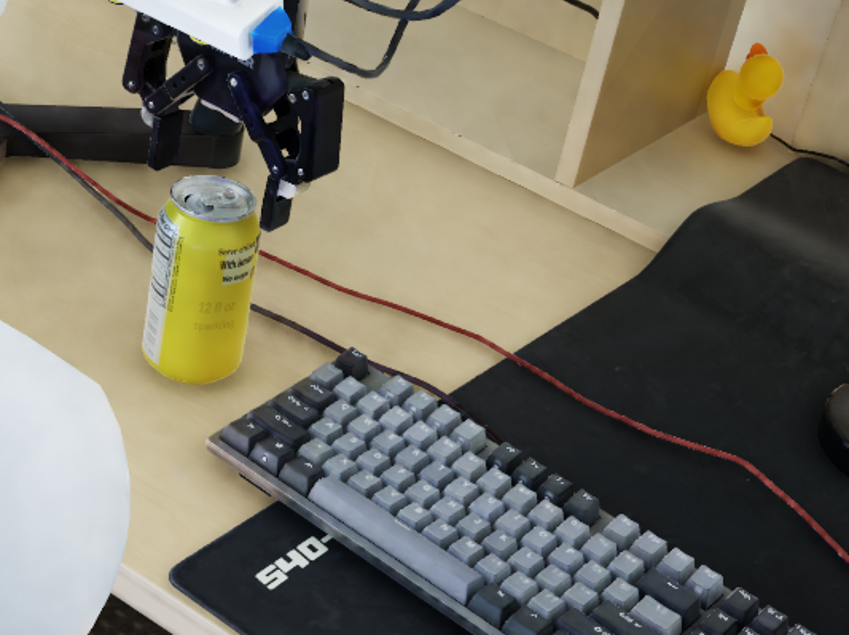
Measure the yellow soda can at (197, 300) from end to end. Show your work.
Physical size ≈ 13.3 cm
Edge pixels: (185, 383), (217, 176)
Apparent size = √((217 − 185)² + (383 − 176)²) = 209 px
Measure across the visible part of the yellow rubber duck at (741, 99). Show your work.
Physical size ≈ 8.7 cm
Edge pixels: (731, 142), (756, 43)
Apparent size = √((756 − 731)² + (142 − 43)²) = 102 px
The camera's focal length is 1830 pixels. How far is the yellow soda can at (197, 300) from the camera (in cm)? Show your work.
Depth = focal length × physical size / apparent size = 1830 × 13.3 / 209 = 116.5 cm
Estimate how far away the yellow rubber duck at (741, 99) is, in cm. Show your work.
Depth = focal length × physical size / apparent size = 1830 × 8.7 / 102 = 156.1 cm
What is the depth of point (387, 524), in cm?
104.2
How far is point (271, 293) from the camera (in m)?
1.290
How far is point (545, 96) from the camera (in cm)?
160.4
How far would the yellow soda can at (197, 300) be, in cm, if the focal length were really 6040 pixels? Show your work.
Depth = focal length × physical size / apparent size = 6040 × 13.3 / 209 = 384.4 cm
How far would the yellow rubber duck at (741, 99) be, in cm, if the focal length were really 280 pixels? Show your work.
Depth = focal length × physical size / apparent size = 280 × 8.7 / 102 = 23.9 cm
